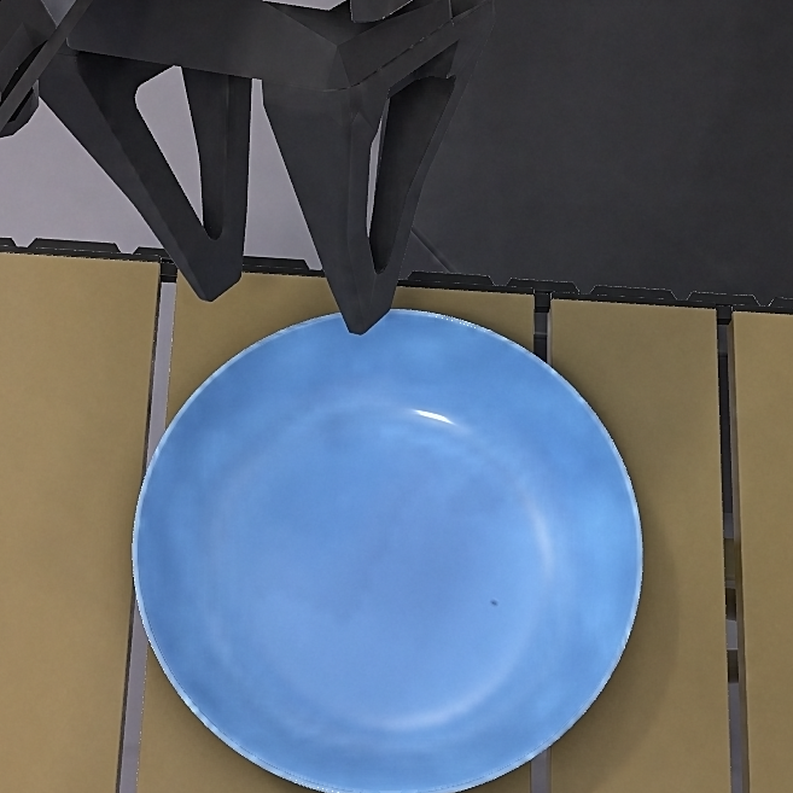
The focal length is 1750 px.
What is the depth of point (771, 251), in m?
0.766
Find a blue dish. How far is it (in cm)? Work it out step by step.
Position in the image: (482, 585)
Endpoints: (133, 554), (643, 554)
Size in the image = 643 - 133 = 510 px
Actual size ≈ 13.4 cm
Depth = focal length · actual size / size in the image = 1750 · 13.4 / 510 = 46.0 cm
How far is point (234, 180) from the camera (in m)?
0.428
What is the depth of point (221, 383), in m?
0.470
